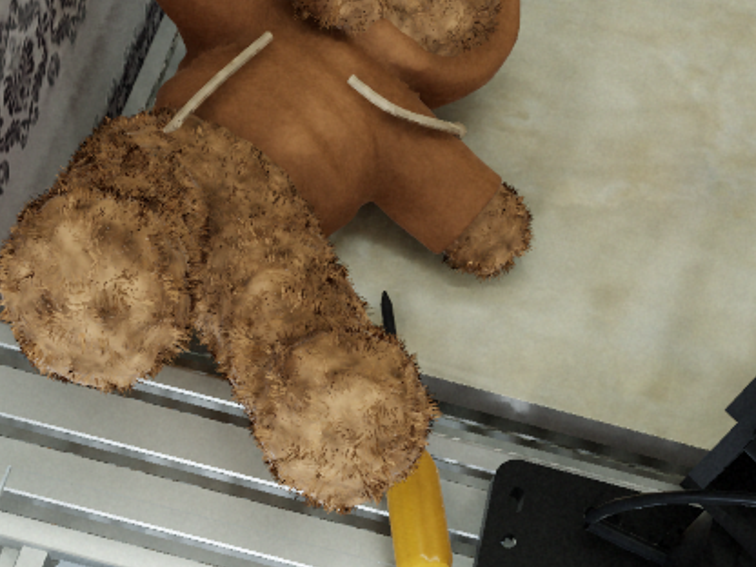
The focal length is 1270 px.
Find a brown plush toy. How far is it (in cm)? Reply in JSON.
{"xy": [198, 235], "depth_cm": 45.3}
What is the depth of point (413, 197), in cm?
53.1
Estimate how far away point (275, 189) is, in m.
0.489
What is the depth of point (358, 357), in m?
0.418
